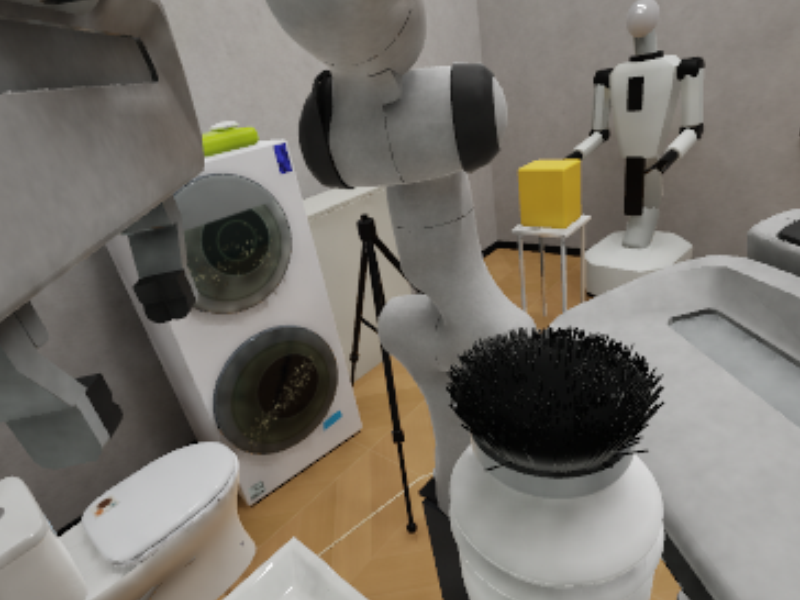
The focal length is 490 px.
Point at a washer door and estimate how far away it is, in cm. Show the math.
Pixel: (249, 409)
Edge pixels: (244, 452), (306, 327)
Span in the image = sqrt((306 - 244)**2 + (452 - 327)**2) = 140 px
Actual span ~ 53.6 cm
Depth = focal length * actual span / span in the image = 490 * 53.6 / 140 = 187.6 cm
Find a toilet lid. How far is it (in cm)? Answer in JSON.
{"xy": [128, 532], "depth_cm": 142.2}
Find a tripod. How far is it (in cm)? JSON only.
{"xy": [374, 271], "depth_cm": 176.2}
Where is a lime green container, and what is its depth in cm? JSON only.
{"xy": [212, 143], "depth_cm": 160.9}
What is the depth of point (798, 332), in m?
0.135
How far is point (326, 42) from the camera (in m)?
0.359
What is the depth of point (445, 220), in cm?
59.7
